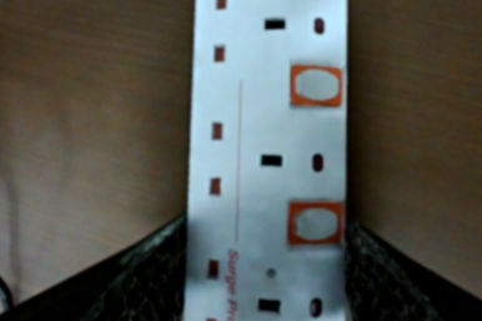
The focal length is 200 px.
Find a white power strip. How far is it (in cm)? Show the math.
Location: (281, 241)
Endpoints: (188, 208), (345, 209)
Apparent size = sqrt((345 - 188)^2 + (209 - 208)^2) = 157 px
Physical size: about 6.3 cm
Distance = focal length * physical size / apparent size = 200 * 6.3 / 157 = 8.0 cm
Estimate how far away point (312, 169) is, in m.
0.075
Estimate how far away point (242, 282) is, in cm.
7.5
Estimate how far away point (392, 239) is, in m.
0.095
